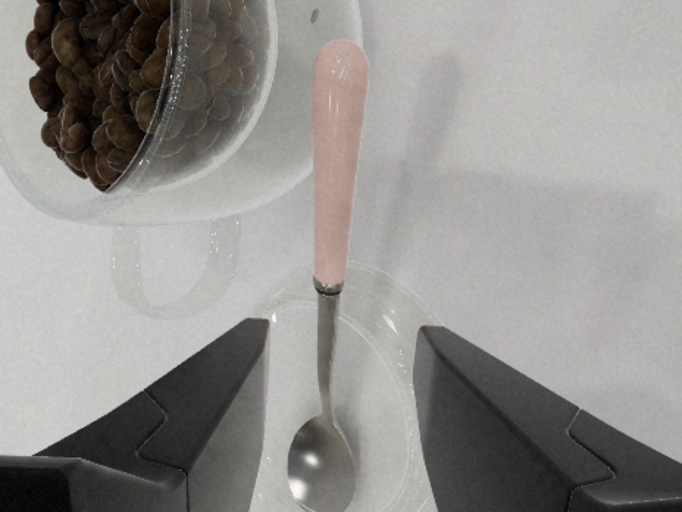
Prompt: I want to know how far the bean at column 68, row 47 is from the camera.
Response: 164mm

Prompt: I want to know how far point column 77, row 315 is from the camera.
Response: 306mm

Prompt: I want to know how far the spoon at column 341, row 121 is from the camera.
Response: 143mm

